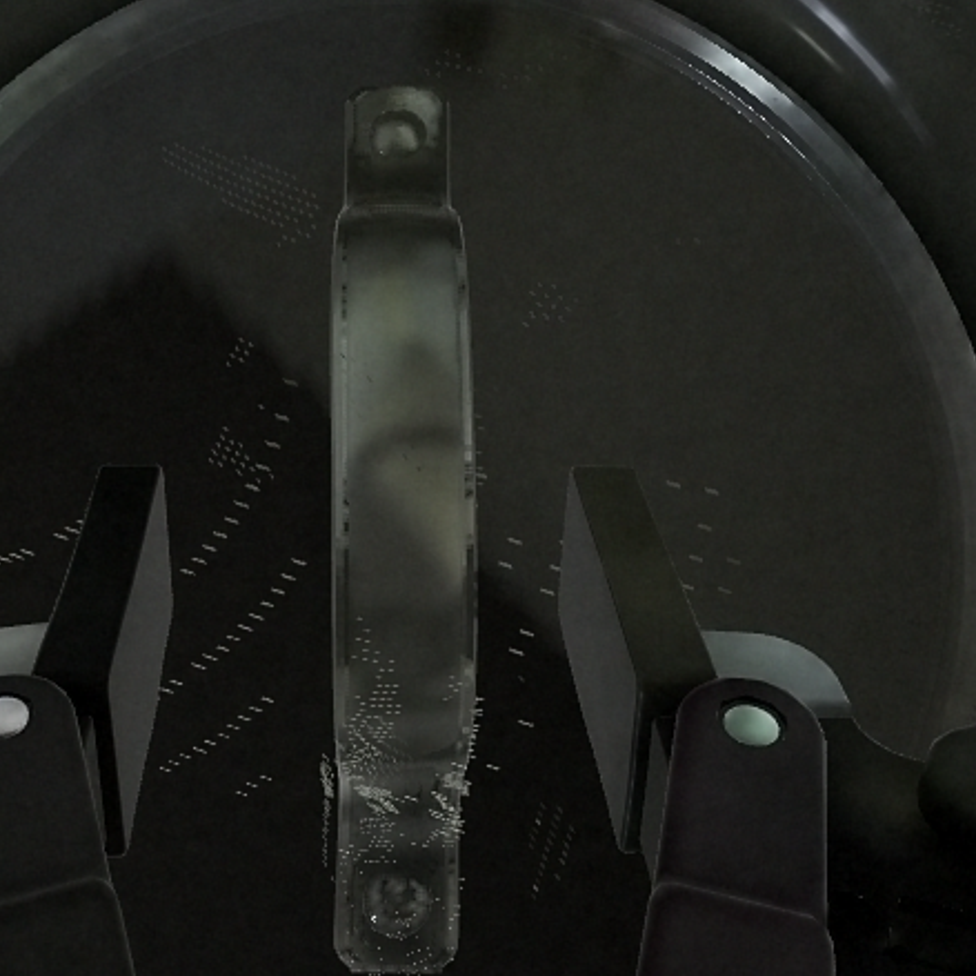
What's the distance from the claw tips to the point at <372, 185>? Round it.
5 centimeters

